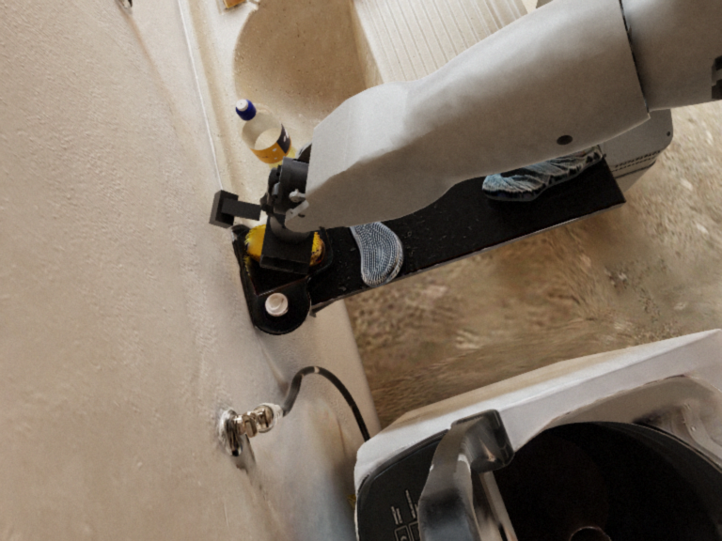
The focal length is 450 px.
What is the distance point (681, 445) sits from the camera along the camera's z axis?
0.696m

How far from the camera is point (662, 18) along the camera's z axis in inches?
10.11

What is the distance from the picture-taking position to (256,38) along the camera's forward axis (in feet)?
3.063

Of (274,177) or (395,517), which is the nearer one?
(274,177)

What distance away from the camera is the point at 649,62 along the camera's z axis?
0.270 meters

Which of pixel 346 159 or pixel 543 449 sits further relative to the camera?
pixel 543 449

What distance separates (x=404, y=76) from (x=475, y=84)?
2.010 ft

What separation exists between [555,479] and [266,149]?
981 millimetres

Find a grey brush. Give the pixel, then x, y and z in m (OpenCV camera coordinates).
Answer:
[377,244], at (0.025, -0.040, 0.693)

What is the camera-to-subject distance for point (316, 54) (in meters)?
1.041

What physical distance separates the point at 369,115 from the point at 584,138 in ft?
0.562

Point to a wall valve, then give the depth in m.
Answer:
[240,423], 0.503 m

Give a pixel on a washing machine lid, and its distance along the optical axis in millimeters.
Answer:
(450, 488), 277 millimeters

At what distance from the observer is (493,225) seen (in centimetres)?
70.1

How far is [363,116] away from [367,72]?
69.1cm

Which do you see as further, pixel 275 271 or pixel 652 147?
pixel 652 147

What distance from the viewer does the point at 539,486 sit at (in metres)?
1.041

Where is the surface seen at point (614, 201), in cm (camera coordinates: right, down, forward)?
(38.2, -10.4, 67.8)

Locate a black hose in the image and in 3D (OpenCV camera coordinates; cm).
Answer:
[293, 389], at (-10.6, 18.8, 71.0)

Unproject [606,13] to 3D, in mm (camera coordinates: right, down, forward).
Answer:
(148, -155, 272)

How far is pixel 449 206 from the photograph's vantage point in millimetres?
721
